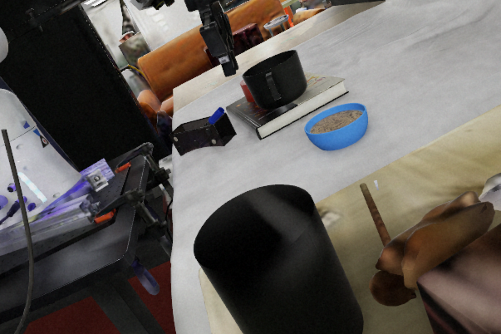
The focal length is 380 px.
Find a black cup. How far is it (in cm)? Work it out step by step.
Pixel: (289, 82)
Opposite edges: (250, 94), (302, 68)
Size in pixels = √((302 − 250)² + (94 − 68)²) = 58 px
Real size ≈ 11.9 cm
Distance = focal length × real size ÷ size in pixels = 380 × 11.9 ÷ 58 = 78.0 cm
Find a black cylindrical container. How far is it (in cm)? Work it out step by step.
Pixel: (292, 309)
Opposite edges: (228, 311), (338, 257)
Size in pixels = √((338 − 228)² + (311 − 257)²) = 123 px
Real size ≈ 7.0 cm
Distance = focal length × real size ÷ size in pixels = 380 × 7.0 ÷ 123 = 21.6 cm
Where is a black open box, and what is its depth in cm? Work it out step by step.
Pixel: (182, 138)
Opposite edges: (172, 142), (233, 127)
Size in pixels = √((233 − 172)² + (142 − 127)²) = 63 px
Real size ≈ 15.6 cm
Distance = focal length × real size ÷ size in pixels = 380 × 15.6 ÷ 63 = 94.1 cm
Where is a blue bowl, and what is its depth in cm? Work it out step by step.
Pixel: (345, 129)
Opposite edges: (309, 139), (367, 115)
Size in pixels = √((367 − 309)² + (139 − 115)²) = 63 px
Real size ≈ 9.3 cm
Distance = focal length × real size ÷ size in pixels = 380 × 9.3 ÷ 63 = 56.1 cm
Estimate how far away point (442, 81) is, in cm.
63.0
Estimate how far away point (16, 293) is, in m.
0.64
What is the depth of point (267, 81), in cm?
74.9
